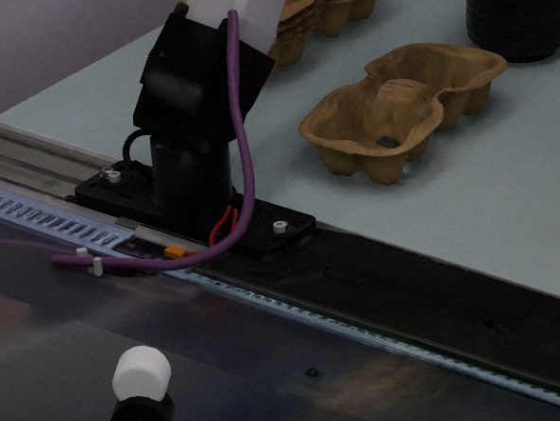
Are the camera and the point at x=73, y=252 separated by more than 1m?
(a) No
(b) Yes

b

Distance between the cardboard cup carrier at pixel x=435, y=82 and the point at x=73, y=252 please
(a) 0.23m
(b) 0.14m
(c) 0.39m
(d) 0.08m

c

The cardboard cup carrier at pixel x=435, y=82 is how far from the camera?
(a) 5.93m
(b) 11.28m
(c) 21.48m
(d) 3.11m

d

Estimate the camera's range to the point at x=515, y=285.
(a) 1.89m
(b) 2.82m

b

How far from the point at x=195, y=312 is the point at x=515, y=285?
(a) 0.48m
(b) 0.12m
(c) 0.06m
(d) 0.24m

d

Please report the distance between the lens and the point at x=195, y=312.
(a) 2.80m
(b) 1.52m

a

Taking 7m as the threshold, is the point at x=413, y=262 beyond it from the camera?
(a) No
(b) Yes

a

